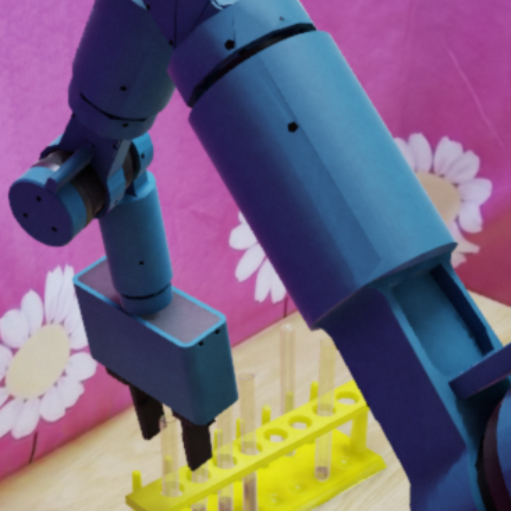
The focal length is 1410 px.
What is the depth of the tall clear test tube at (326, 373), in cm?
137.4
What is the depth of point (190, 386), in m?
1.09
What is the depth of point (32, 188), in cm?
95.7
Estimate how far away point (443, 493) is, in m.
0.64
